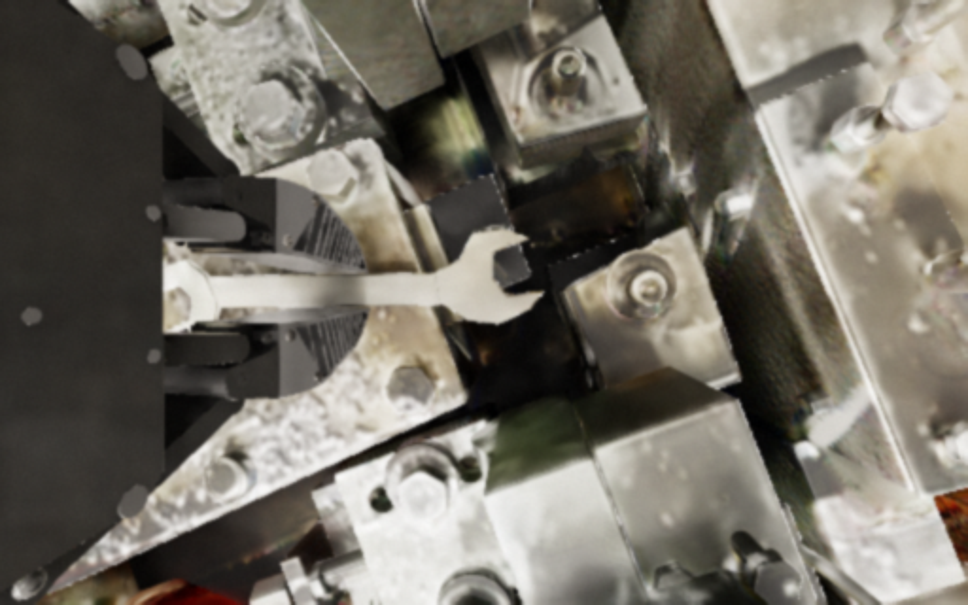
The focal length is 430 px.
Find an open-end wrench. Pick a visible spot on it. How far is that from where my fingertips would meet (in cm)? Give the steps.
Where the fingertips would meet: pixel (339, 290), depth: about 18.6 cm
Open-end wrench: pixel (486, 301), depth: about 17.6 cm
Forward = object depth - fingertip depth = 17.6 - 18.6 = -1.0 cm
Right of the fingertips: about 6.4 cm
Down from the fingertips: about 0.5 cm
Distance = sqrt(forward^2 + right^2 + down^2) = sqrt((-1.0)^2 + 6.4^2 + 0.5^2) = 6.5 cm
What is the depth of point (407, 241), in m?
0.194
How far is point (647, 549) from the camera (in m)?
0.128
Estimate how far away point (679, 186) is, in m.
0.200
